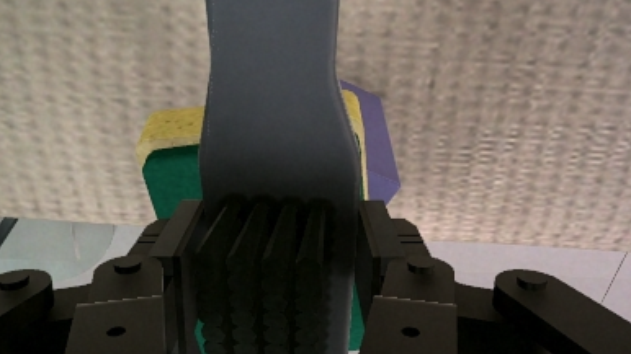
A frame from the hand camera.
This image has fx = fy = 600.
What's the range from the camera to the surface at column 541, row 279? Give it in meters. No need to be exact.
The depth is 0.10 m.
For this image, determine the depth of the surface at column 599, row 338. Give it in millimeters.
It's 88 mm away.
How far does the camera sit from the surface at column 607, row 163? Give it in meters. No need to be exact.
Roughly 0.31 m.
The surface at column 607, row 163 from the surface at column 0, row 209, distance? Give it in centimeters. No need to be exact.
I get 33 cm.
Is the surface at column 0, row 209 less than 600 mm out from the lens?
Yes.
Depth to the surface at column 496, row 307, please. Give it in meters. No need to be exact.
I'd say 0.10 m.
